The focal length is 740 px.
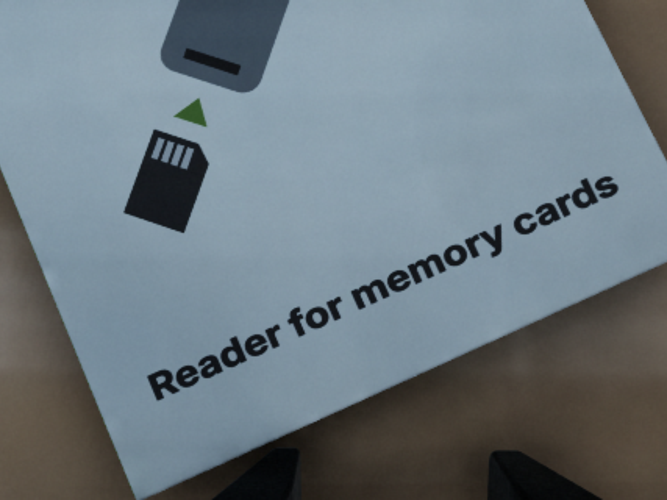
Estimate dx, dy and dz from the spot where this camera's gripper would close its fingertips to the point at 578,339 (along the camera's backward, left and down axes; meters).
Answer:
(-0.007, -0.028, -0.021)

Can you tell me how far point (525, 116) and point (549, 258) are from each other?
19 millimetres

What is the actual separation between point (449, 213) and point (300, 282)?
0.02 m

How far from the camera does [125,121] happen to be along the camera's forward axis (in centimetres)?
9.9

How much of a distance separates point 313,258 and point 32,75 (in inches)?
1.80

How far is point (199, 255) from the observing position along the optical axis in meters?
0.10

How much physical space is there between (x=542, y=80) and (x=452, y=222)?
2.3cm

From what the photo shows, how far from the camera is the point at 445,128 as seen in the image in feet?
0.33

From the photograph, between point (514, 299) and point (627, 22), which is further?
point (627, 22)

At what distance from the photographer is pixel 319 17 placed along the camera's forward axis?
0.331 feet

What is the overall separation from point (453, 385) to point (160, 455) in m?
0.04

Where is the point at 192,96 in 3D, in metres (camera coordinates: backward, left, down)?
(-0.100, 0.019, -0.021)

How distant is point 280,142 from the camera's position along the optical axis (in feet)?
0.33

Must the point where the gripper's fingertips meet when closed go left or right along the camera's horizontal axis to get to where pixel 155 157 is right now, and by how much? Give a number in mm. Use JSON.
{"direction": "left", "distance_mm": 33}

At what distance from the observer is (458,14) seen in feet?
0.33

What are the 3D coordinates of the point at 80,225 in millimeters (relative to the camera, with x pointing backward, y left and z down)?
(-98, 34, -3)

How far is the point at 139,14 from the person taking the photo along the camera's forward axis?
0.10m

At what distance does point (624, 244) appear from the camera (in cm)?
9.8

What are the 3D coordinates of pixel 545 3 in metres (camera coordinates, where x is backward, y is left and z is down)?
(-0.101, -0.029, -0.033)

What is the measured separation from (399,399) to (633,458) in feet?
0.12

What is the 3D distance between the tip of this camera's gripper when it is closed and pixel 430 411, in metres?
0.01

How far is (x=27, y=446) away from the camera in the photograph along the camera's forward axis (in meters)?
0.11

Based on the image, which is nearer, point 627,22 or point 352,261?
point 352,261
